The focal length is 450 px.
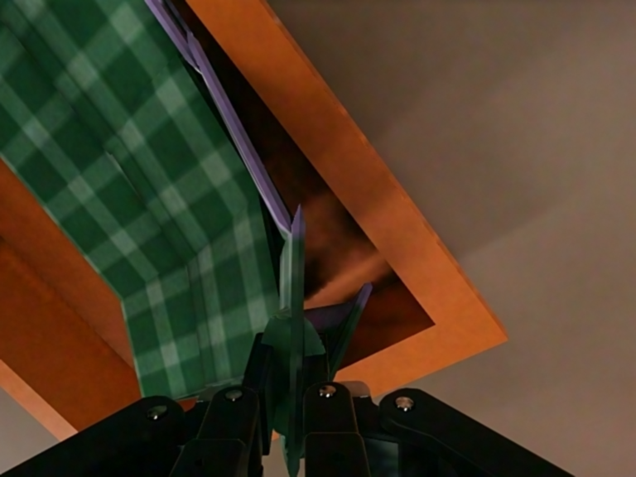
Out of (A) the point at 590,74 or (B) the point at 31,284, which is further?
(B) the point at 31,284

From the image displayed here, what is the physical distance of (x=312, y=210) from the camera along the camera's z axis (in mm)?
257

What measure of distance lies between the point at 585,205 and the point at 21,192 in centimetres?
33.9

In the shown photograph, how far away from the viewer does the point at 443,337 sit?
0.20 meters

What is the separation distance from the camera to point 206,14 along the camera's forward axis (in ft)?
0.55

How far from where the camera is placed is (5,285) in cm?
30.6

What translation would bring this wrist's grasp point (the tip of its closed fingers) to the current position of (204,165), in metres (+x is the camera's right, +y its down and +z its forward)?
(-0.047, -0.081, 0.065)

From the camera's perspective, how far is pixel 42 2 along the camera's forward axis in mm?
223

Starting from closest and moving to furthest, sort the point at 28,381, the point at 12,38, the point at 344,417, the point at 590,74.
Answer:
the point at 344,417 < the point at 590,74 < the point at 12,38 < the point at 28,381

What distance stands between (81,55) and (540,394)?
0.32 meters

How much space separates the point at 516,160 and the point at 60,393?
312 millimetres

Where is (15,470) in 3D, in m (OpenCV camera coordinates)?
(-0.060, 0.046, 0.089)

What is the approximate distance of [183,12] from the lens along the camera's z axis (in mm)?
227

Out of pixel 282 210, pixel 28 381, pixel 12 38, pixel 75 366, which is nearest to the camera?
pixel 282 210

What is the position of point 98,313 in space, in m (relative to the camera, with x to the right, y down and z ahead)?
(-0.161, 0.055, 0.331)

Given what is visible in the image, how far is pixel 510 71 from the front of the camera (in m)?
0.21

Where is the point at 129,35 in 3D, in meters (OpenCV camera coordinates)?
(-0.091, -0.098, 0.217)

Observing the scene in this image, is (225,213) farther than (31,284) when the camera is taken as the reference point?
No

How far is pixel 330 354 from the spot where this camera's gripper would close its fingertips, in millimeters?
25

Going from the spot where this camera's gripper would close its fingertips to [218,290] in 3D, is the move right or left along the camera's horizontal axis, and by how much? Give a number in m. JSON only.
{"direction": "left", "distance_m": 0.044}

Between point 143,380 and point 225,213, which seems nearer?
point 225,213

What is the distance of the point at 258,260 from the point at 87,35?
0.14 m

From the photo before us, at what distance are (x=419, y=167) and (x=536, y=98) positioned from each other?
6.2 centimetres

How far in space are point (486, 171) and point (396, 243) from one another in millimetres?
78

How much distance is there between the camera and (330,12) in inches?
8.51

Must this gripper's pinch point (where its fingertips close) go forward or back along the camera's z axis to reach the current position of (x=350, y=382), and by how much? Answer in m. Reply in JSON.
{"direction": "back", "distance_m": 0.030}

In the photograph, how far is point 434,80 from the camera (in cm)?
21.8
